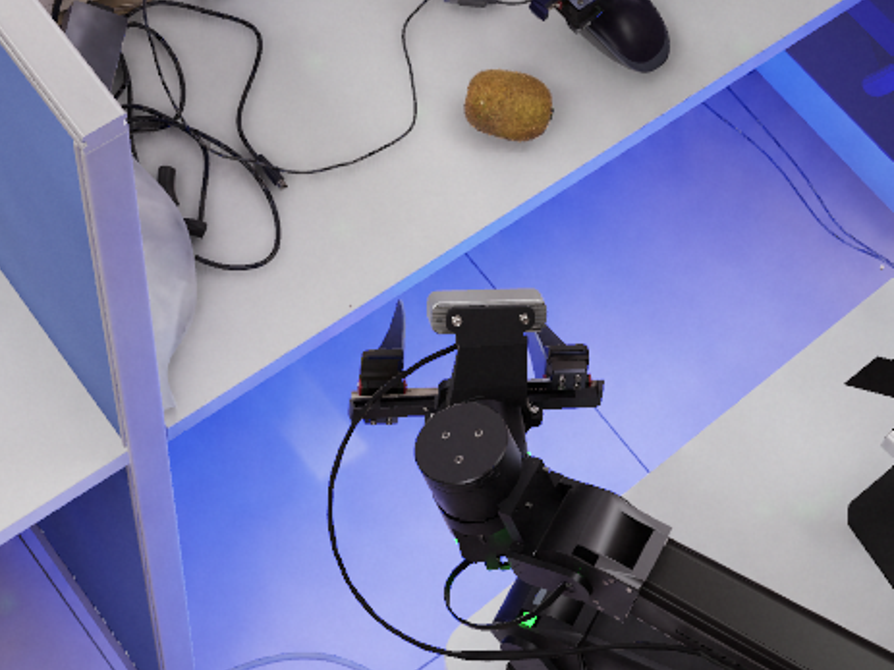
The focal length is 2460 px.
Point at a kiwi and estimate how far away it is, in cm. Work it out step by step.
Position in the image: (516, 114)
Endpoints: (467, 94), (551, 115)
Apparent size = √((551 - 467)² + (115 - 94)²) = 87 px
Physical size ≈ 7.0 cm
Depth = focal length · physical size / apparent size = 2460 · 7.0 / 87 = 197.9 cm
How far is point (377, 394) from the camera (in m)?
1.659
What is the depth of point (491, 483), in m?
1.544
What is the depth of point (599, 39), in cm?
202.5
